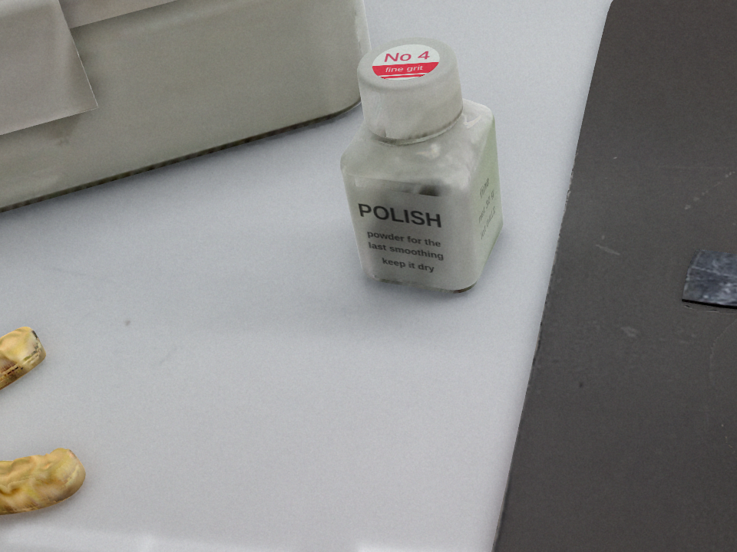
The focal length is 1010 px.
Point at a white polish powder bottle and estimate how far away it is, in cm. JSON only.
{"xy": [451, 238], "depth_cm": 31.0}
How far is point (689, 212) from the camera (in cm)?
33.4
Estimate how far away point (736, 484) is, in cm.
25.2
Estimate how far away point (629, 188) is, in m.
0.349
